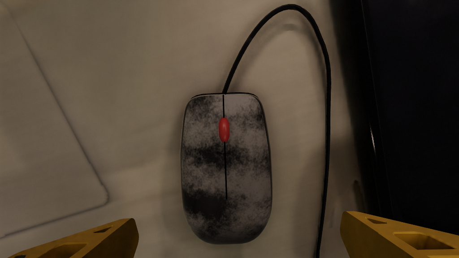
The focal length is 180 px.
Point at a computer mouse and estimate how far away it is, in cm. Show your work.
Pixel: (223, 153)
Endpoints: (180, 170), (271, 166)
Size in pixels = √((271 − 180)² + (170 − 166)²) = 91 px
Actual size ≈ 5.3 cm
Depth = focal length × actual size ÷ size in pixels = 180 × 5.3 ÷ 91 = 10.5 cm
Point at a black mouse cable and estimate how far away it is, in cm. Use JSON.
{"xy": [264, 20], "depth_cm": 10.7}
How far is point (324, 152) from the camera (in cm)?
13.6
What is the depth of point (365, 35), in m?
0.10
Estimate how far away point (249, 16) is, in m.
0.12
